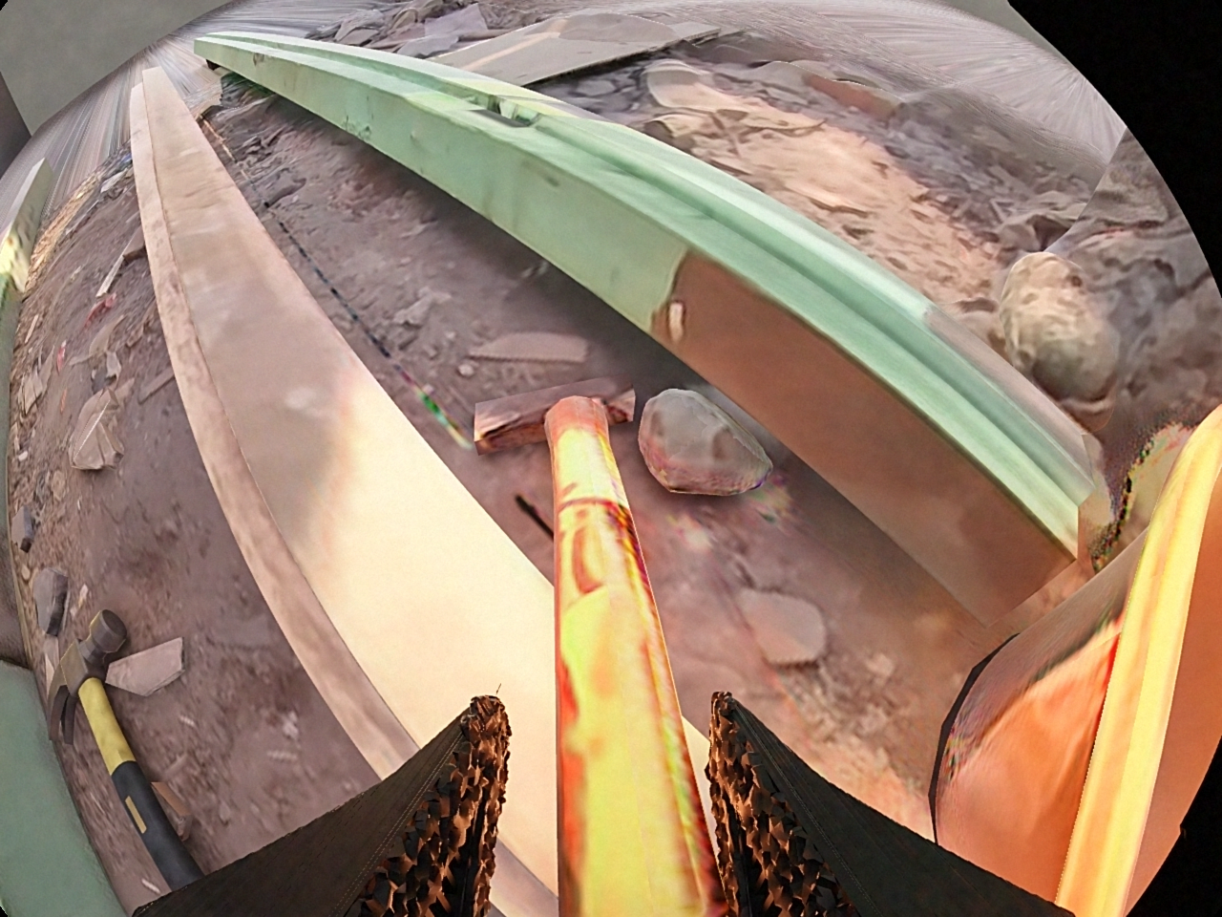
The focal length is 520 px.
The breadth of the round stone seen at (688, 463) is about 2.4 inches.
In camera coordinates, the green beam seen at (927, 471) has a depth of 6.2 inches.
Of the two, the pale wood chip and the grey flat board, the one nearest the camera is the pale wood chip.
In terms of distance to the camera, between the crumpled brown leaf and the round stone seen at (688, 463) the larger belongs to the crumpled brown leaf.
